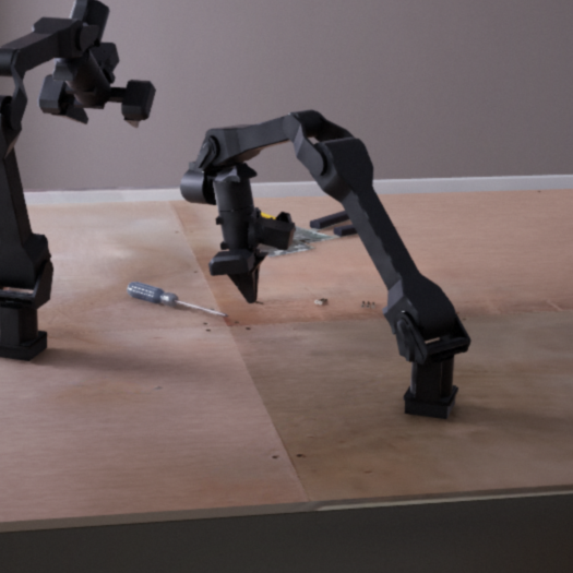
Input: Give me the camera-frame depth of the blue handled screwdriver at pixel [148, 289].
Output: 2.43 m
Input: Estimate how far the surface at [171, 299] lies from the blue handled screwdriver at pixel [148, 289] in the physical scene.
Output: 0.05 m
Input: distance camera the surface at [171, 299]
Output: 2.41 m
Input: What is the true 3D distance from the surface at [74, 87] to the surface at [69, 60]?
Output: 0.06 m
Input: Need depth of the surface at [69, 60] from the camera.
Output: 2.25 m
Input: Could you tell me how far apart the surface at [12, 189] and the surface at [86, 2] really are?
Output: 0.37 m
